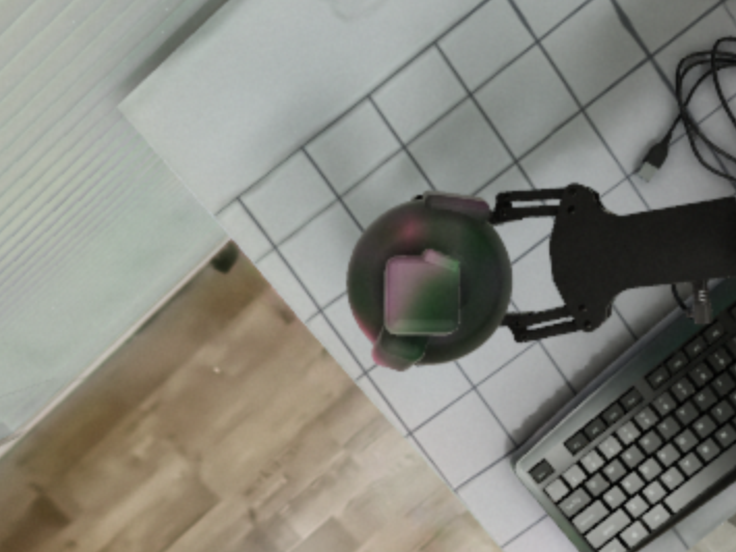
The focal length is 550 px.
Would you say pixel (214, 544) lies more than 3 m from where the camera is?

No

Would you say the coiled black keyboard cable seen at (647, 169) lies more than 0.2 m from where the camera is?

Yes

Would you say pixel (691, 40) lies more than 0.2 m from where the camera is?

Yes

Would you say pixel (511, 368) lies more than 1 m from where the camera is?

No

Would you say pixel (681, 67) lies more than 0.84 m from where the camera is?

No

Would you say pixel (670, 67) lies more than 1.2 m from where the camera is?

No

